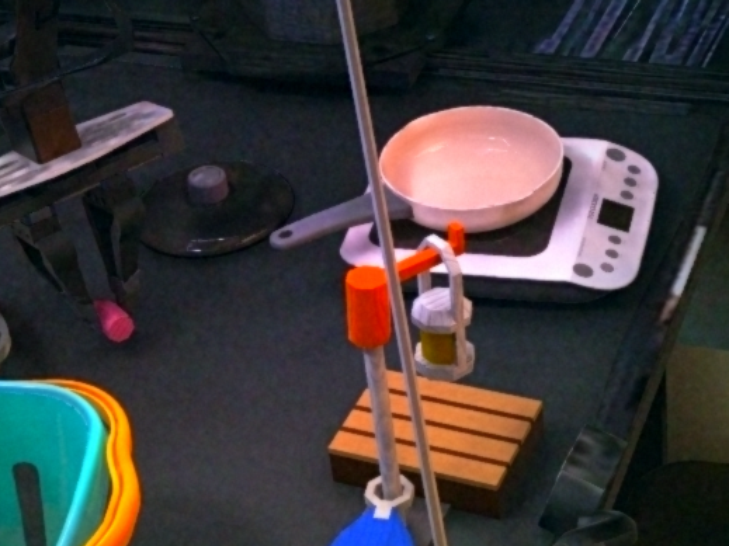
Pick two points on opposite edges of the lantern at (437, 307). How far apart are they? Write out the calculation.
Real span ≈ 3.1 cm
Opposite edges: (411, 309), (471, 306)
Span in the image = √((471 - 411)² + (309 - 306)²) = 60 px
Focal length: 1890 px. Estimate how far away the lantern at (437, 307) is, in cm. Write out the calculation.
Depth = focal length × real span / span in the image = 1890 × 3.1 / 60 = 97.7 cm
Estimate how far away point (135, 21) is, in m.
1.497
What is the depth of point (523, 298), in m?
1.158
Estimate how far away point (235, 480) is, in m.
1.080
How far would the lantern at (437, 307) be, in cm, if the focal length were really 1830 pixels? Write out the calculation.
Depth = focal length × real span / span in the image = 1830 × 3.1 / 60 = 94.5 cm
